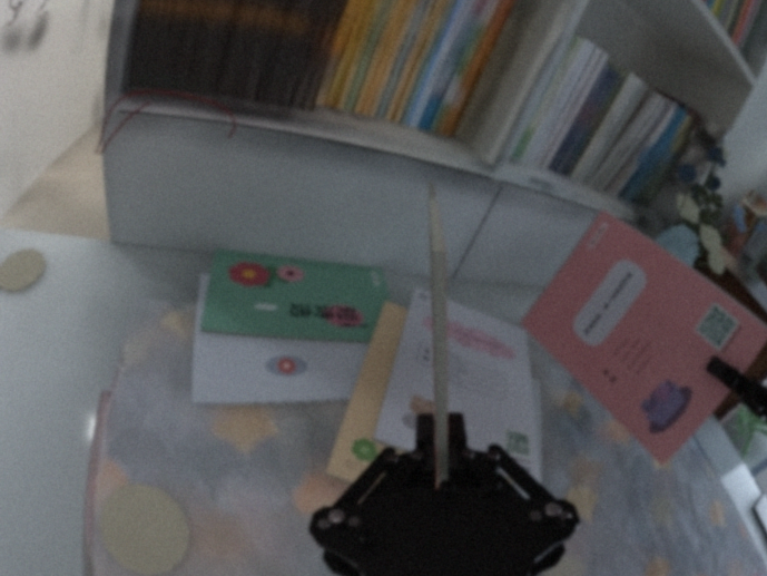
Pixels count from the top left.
**Homework: in the wrist camera image, how far above or below the gripper axis is the cabinet seen at (x=366, y=192) in millimetres?**
65 mm up.

**Left of the end effector or right of it, where's the cabinet seen at (x=366, y=192)?**
Left.

**I want to know how far the books seen at (x=438, y=93) is from the camera. (Unit: millimetres)**
460 mm.

**Does the end effector have to travel left to line up with the pink book seen at (x=658, y=392)? Write 1 for yes and 0 for no.**
0

**How far laterally do the gripper fingers have to travel to be aligned with the green book seen at (x=237, y=290) in millimetres?**
219 mm to the left.

**How far above or below the gripper's pointing line is the books seen at (x=438, y=93) in the wrist camera image in millimetres?**
190 mm up.

**Tell me how much farther the gripper must advance to line up with the cabinet seen at (x=366, y=192). (Unit: millimetres)**
306 mm.

